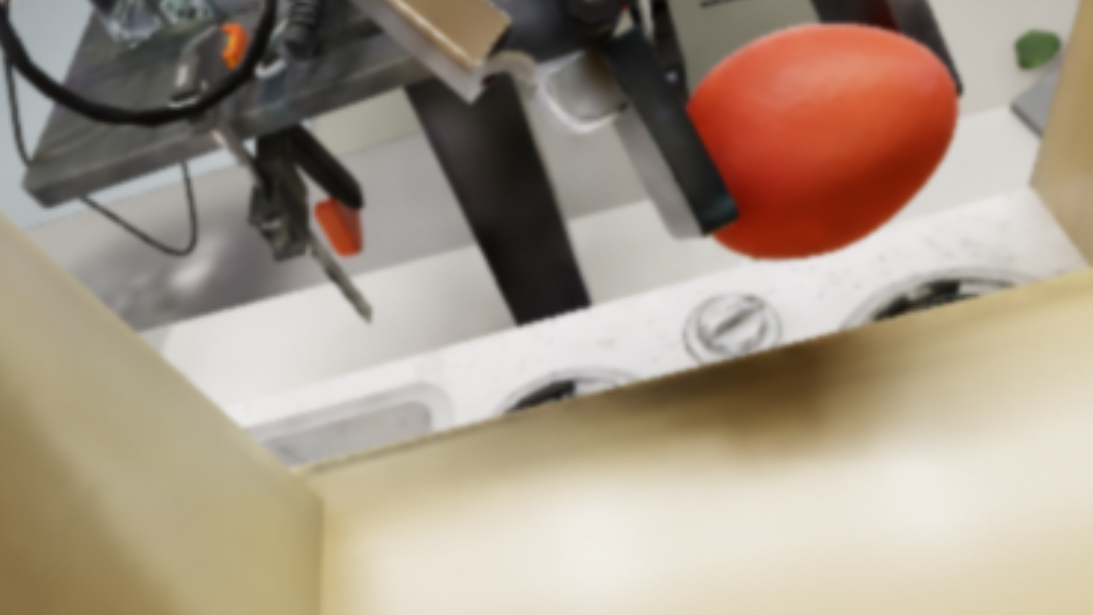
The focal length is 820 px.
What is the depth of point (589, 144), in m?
1.432
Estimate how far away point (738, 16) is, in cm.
148.9
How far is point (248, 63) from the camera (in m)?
0.250
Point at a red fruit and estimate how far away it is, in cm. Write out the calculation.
Pixel: (812, 158)
Endpoints: (807, 24), (849, 245)
Size in the image = √((849 - 807)² + (245 - 24)²) = 225 px
Real size ≈ 3.7 cm
Depth = focal length · real size / size in the image = 820 · 3.7 / 225 = 13.5 cm
